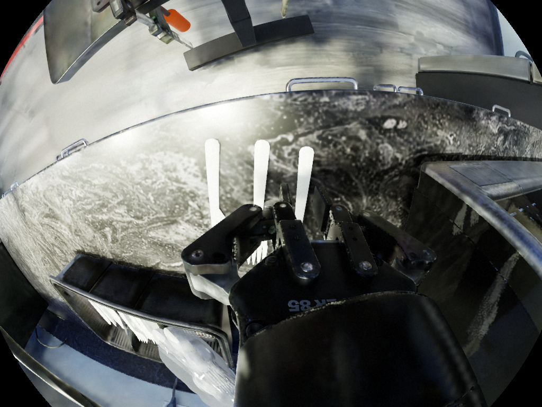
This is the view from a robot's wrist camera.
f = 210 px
* **the surface at (283, 37) z-depth:** 0.64 meters.
* **lens-to-disposable fork at pixel (303, 162) distance:** 0.17 meters.
* **depth reading for the surface at (88, 100):** 0.78 meters.
* **distance from camera to the surface at (168, 200):** 0.19 meters.
* **the surface at (365, 42) depth estimate:** 0.71 meters.
* **dist the surface at (365, 42) to the disposable fork at pixel (303, 162):** 1.01 meters.
* **depth at the surface at (424, 143):** 0.16 meters.
